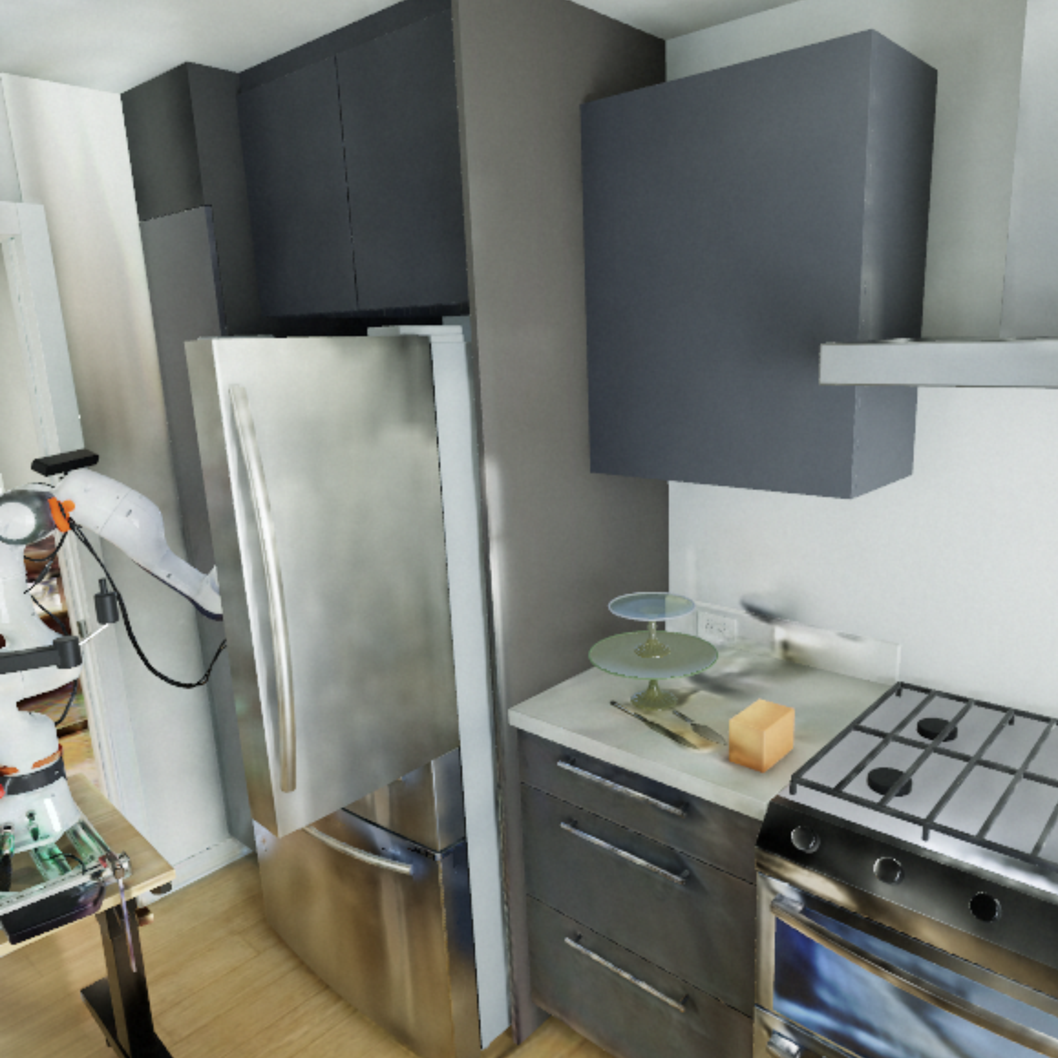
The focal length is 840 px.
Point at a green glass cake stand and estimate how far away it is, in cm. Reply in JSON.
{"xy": [687, 649], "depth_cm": 193.9}
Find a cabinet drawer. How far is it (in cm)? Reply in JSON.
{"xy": [660, 927], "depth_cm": 178.1}
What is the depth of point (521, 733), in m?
1.95
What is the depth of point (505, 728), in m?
1.93
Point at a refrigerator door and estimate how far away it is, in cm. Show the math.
Location: (326, 536)
Endpoints: (306, 338), (343, 805)
Size in pixels = √((343 - 306)² + (805 - 338)²) = 468 px
True size ≈ 86.9 cm
Depth = focal length × true size / size in pixels = 840 × 86.9 / 468 = 156.0 cm
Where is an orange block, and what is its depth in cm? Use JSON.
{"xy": [773, 730], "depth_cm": 161.7}
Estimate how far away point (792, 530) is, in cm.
209.4
